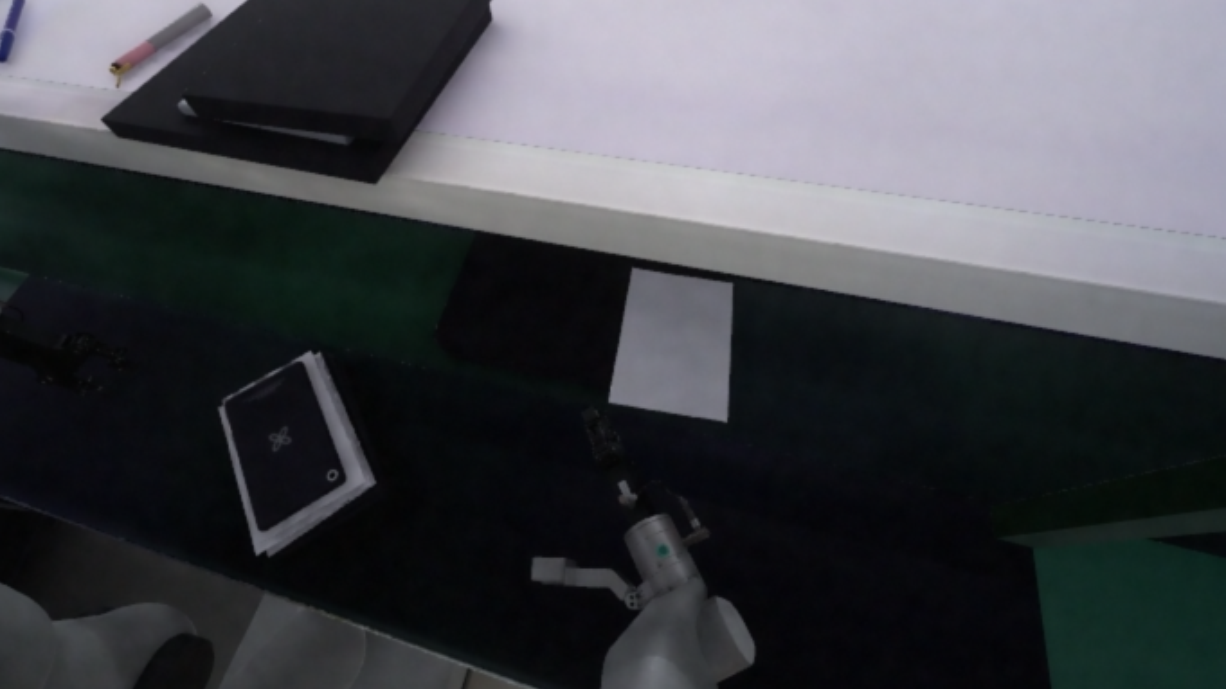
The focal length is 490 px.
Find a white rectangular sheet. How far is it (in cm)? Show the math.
Pixel: (679, 331)
Opposite edges: (621, 335), (730, 352)
Apparent size = √((730 - 621)² + (352 - 335)²) = 110 px
True size ≈ 16.0 cm
Depth = focal length · true size / apparent size = 490 · 16.0 / 110 = 71.3 cm
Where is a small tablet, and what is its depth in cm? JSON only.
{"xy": [299, 465], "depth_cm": 66.3}
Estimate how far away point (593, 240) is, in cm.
37.5
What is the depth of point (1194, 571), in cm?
59.5
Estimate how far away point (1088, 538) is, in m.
0.535
